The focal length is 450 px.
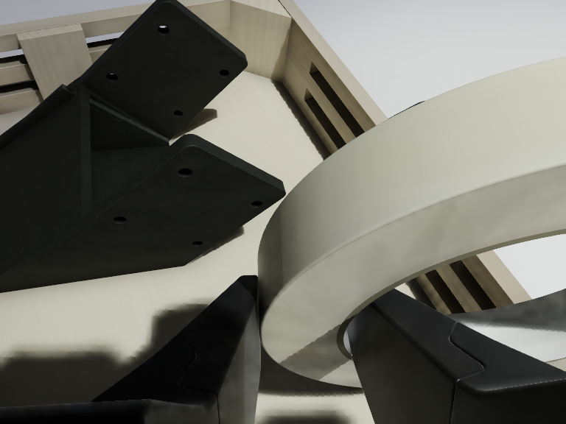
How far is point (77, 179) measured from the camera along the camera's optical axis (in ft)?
0.622

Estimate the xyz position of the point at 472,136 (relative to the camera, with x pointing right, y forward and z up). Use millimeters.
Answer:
(25, 60, 10)

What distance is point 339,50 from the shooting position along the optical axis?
336mm

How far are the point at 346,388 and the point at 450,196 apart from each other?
0.162 m

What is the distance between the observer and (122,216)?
175mm

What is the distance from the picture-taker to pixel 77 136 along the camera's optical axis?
0.202 meters

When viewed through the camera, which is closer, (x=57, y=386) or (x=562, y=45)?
(x=57, y=386)

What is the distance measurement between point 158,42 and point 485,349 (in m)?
0.196

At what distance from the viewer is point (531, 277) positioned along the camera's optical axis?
244 mm

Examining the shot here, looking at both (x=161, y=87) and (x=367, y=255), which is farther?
(x=161, y=87)

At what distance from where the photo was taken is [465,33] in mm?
370

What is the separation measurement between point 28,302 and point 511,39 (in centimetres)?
39.7

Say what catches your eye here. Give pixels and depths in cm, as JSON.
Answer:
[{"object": "cream white masking tape", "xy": [399, 182], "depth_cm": 6.2}, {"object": "black angular holder", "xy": [159, 208], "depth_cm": 17.6}]

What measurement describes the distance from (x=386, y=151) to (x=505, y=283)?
0.463 ft

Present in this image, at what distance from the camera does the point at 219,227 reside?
19.7 centimetres

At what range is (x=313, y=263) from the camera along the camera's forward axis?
0.070 metres

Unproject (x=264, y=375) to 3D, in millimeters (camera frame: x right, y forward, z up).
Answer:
(-8, 196, -72)

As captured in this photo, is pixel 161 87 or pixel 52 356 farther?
pixel 161 87
